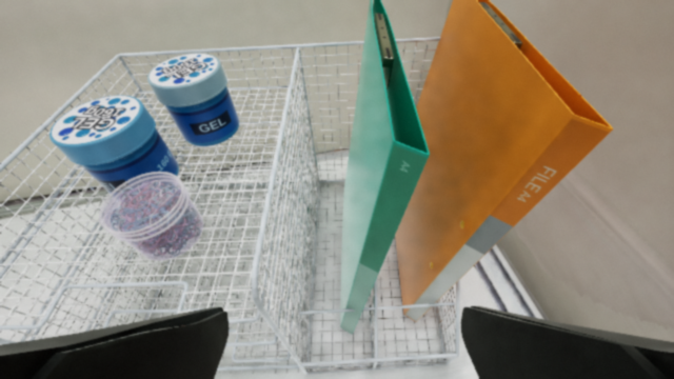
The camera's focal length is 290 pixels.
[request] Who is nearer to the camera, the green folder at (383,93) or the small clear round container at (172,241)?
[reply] green folder
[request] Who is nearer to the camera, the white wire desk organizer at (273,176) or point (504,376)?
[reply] point (504,376)
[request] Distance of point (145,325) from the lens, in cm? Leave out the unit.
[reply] 6.5
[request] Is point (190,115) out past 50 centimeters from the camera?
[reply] No
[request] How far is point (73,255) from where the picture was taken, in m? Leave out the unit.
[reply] 0.468
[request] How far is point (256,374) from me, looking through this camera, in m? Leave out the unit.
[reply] 0.348
